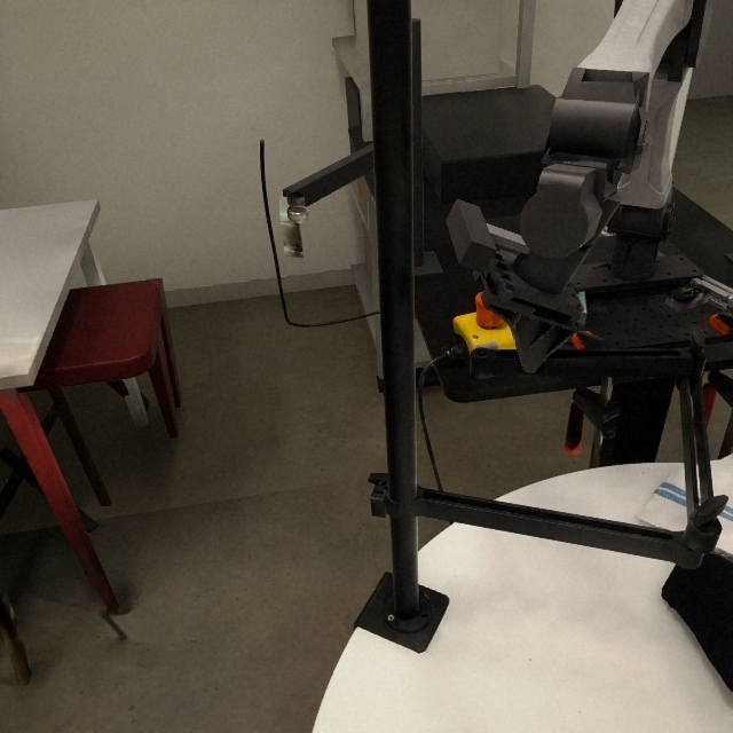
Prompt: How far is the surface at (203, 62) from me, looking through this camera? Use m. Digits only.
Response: 2.25

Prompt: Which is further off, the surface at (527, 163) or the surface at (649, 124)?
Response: surface at (527, 163)

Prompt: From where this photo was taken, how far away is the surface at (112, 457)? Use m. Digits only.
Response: 2.05

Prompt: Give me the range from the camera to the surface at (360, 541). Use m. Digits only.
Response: 1.74

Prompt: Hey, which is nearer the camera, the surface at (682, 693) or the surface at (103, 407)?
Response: surface at (682, 693)

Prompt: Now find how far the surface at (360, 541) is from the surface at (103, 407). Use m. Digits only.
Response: 1.03

